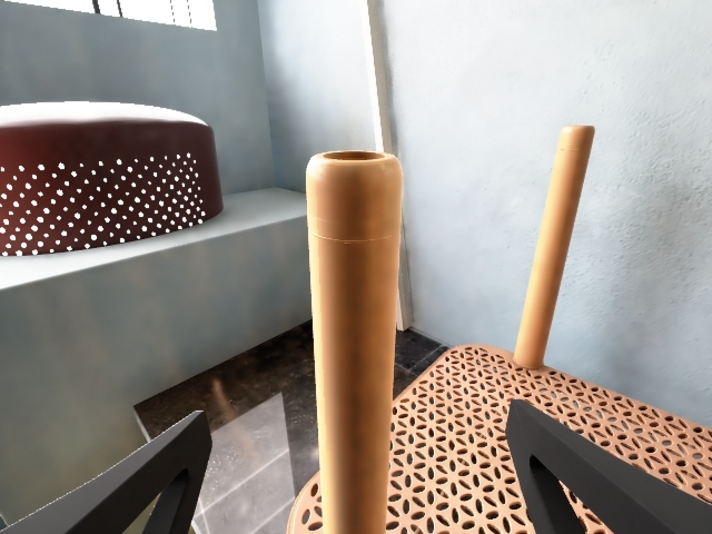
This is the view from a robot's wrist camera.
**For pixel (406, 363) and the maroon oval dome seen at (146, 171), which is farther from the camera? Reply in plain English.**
Pixel (406, 363), by depth.

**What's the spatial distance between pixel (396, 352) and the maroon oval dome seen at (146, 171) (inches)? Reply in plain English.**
About 24.1 inches.

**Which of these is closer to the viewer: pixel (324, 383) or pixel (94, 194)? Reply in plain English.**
Pixel (324, 383) is the nearer one.

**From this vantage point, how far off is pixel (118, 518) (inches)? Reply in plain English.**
I'd estimate 2.7 inches.

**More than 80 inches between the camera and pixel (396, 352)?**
no

